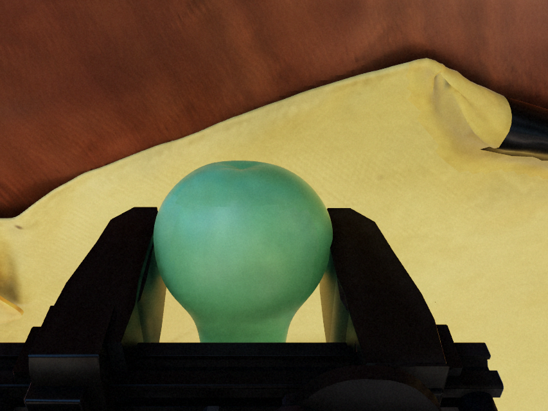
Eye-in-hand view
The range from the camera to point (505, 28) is 14.5 centimetres.
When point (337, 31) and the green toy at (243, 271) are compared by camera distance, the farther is point (337, 31).
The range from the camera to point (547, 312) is 23.4 centimetres.
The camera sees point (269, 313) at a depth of 11.7 centimetres.
